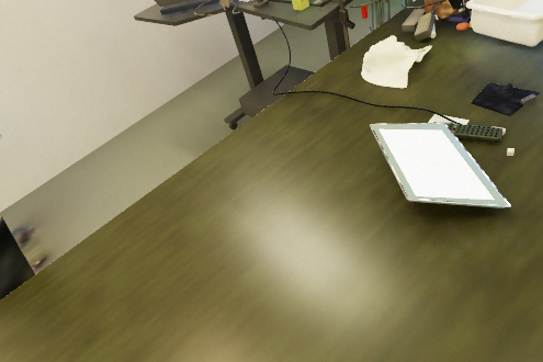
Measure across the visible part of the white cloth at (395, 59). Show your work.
Actual size ≈ 13.0 cm
Opposite edges: (389, 86), (399, 43)
Size in the image = √((399 - 389)² + (86 - 43)²) = 44 px
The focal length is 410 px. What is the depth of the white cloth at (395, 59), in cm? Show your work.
Depth = focal length · actual size / size in the image = 410 · 13.0 / 44 = 121.1 cm
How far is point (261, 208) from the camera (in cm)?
106.5
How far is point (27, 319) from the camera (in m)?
1.020
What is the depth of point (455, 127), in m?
1.048
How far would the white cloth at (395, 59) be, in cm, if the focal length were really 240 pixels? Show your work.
Depth = focal length · actual size / size in the image = 240 · 13.0 / 44 = 70.9 cm
